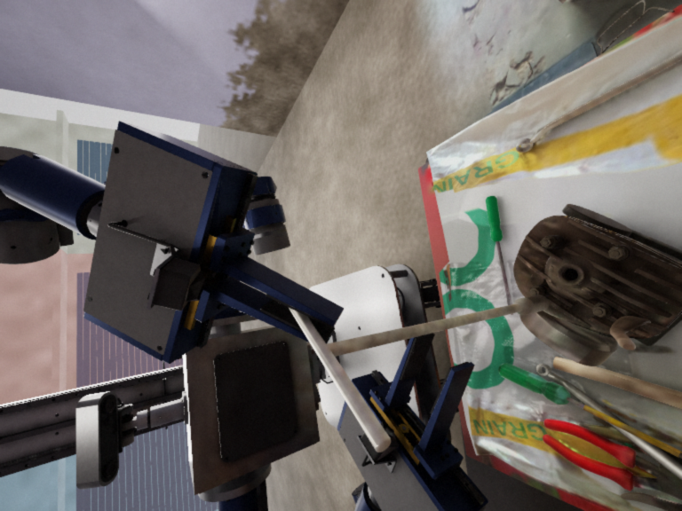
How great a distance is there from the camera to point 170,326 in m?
0.207

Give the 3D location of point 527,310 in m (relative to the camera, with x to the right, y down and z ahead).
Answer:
(0.180, 0.053, 0.277)

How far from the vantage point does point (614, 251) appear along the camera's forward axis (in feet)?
0.914

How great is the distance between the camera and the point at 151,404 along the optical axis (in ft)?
2.495

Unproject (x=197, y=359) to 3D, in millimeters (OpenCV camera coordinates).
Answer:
(-295, 215, 589)

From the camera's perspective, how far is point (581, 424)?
0.441 metres

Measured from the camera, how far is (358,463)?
1.060 feet

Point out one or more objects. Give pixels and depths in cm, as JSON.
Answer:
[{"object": "long thin brown rod", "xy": [675, 59], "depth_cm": 33.7}, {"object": "red handled pliers", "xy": [665, 478], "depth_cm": 35.9}, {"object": "silver ring spanner", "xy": [661, 456], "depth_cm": 35.7}, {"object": "dark grey pliers", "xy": [637, 496], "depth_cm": 39.1}, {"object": "green screwdriver", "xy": [538, 387], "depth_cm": 46.8}]

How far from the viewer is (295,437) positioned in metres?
0.650

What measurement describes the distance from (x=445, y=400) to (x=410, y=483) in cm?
9.0

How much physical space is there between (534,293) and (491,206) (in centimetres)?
24.1

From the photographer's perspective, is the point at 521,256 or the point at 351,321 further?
the point at 351,321

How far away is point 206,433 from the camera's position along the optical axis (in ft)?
1.865

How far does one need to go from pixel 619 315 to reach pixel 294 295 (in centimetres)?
33.9

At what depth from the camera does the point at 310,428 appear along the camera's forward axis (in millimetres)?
672

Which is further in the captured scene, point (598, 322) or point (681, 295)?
point (598, 322)

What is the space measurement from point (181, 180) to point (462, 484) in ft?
1.071

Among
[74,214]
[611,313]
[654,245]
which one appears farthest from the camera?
[654,245]
